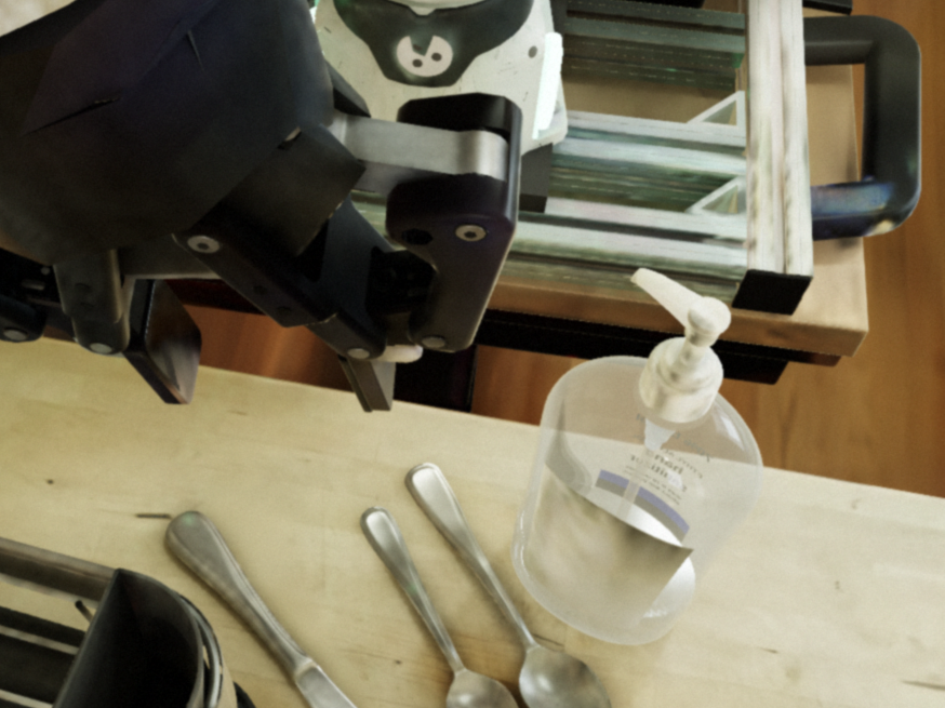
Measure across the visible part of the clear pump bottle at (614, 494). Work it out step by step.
Real span ~ 9.6 cm
Edges: (534, 456), (724, 548)
Span in the image = sqrt((724 - 534)**2 + (548 - 456)**2) = 211 px
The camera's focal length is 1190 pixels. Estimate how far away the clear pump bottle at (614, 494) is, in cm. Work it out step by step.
Distance from the camera = focal length * real span / span in the image = 1190 * 9.6 / 211 = 54.1 cm
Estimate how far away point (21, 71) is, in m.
0.147
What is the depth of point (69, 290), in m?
0.241
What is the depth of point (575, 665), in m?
0.645
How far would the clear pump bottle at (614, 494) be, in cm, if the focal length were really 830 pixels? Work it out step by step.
Distance from the camera = focal length * real span / span in the image = 830 * 9.6 / 211 = 37.8 cm
